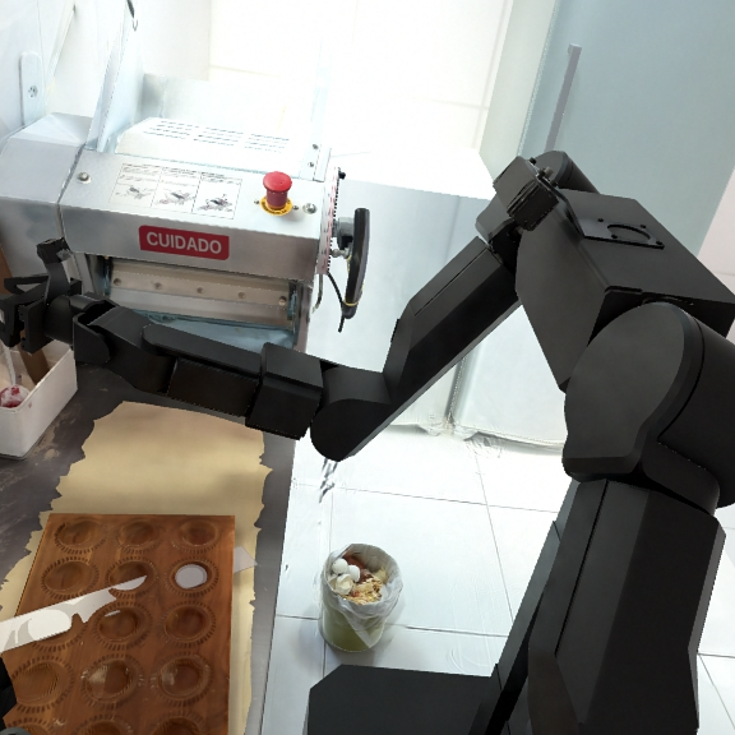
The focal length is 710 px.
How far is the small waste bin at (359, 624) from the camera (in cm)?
172.8
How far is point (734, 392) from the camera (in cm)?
46.3
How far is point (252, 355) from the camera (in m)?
0.90
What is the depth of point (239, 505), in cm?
95.0
